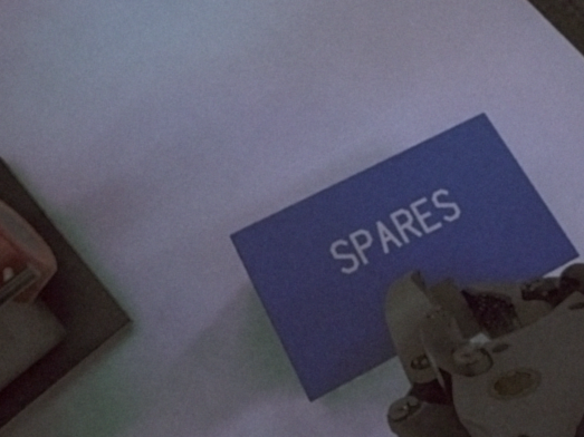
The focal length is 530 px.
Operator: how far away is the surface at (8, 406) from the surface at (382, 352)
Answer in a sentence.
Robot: From the surface at (382, 352) to the surface at (8, 406) it is 213 mm.
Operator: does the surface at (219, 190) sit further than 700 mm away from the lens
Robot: No
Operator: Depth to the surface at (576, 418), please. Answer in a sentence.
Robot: The surface at (576, 418) has a depth from the camera of 97 mm.
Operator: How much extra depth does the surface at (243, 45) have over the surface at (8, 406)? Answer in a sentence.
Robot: The difference in camera distance, the surface at (243, 45) minus the surface at (8, 406), is 72 mm.
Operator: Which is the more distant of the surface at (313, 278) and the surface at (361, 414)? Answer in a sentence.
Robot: Given the surface at (313, 278) and the surface at (361, 414), the farther one from the lens is the surface at (361, 414).
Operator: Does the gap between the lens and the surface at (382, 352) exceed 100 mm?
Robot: Yes
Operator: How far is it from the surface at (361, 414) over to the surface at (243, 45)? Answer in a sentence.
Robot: The estimated distance from the surface at (243, 45) to the surface at (361, 414) is 255 mm.
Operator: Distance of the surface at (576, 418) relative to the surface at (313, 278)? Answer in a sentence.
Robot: Between the surface at (313, 278) and the surface at (576, 418), the distance is 148 mm.
